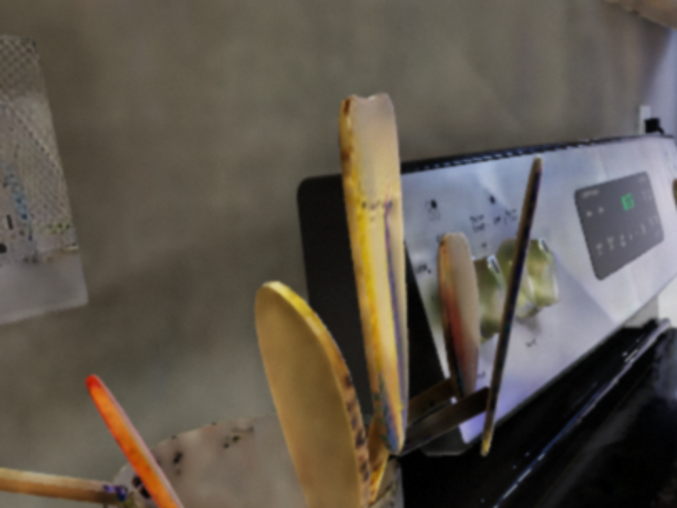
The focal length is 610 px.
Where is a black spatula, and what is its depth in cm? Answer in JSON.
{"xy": [441, 425], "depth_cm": 25.3}
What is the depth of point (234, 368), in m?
0.386
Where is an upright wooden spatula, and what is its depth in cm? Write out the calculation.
Position in the image: (384, 250)
Edges: (364, 98), (394, 454)
Size in the image = sqrt((394 - 364)^2 + (454 - 98)^2) = 357 px
Physical size: about 11.2 cm
Depth = focal length * physical size / size in the image = 610 * 11.2 / 357 = 19.1 cm
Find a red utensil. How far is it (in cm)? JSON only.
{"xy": [144, 465], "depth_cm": 19.5}
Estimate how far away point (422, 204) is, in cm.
34.4
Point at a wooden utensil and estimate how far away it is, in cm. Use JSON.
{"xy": [320, 440], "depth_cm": 14.1}
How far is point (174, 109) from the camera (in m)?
0.337
